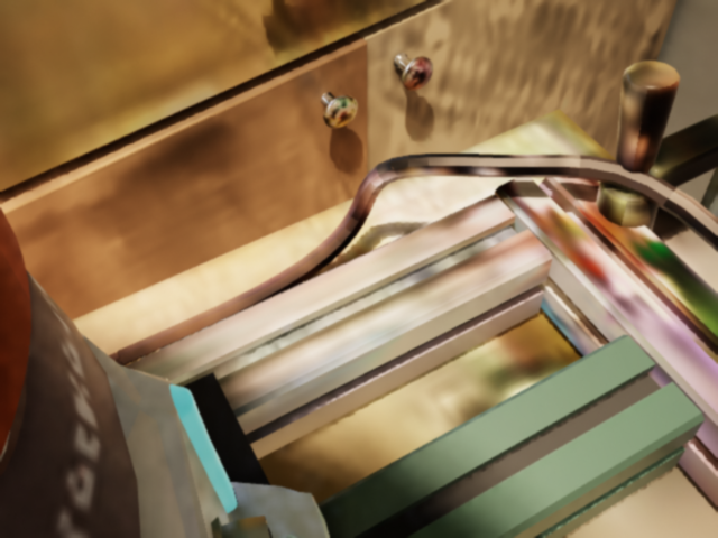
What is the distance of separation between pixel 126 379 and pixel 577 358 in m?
0.216

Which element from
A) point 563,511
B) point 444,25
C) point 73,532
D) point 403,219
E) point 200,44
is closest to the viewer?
point 73,532

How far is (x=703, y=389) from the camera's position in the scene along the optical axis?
0.275 metres

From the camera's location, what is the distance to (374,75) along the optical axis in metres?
0.670

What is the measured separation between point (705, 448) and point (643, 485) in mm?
26

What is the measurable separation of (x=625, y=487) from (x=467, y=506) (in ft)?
0.211

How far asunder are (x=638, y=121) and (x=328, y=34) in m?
0.360

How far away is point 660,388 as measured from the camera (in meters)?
0.284

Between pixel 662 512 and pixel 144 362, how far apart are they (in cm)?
19.4

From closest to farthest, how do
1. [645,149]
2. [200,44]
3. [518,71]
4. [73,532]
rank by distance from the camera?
[73,532], [645,149], [200,44], [518,71]

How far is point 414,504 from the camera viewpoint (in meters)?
0.256

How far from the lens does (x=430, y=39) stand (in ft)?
2.241

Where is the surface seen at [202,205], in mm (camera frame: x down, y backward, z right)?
(-50, -643, -124)

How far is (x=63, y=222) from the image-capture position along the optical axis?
56.7 centimetres

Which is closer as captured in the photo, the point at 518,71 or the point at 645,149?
the point at 645,149

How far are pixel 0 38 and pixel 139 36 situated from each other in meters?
0.085

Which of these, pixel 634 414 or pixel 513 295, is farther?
pixel 513 295

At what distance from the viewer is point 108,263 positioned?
2.041ft

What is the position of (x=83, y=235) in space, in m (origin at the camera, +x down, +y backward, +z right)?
(-0.024, -0.587, -0.199)

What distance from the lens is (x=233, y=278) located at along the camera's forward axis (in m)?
0.365

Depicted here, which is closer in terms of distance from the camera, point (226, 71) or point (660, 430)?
point (660, 430)

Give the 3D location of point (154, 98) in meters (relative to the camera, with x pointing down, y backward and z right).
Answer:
(-0.116, -0.549, -0.138)

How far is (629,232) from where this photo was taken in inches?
12.57
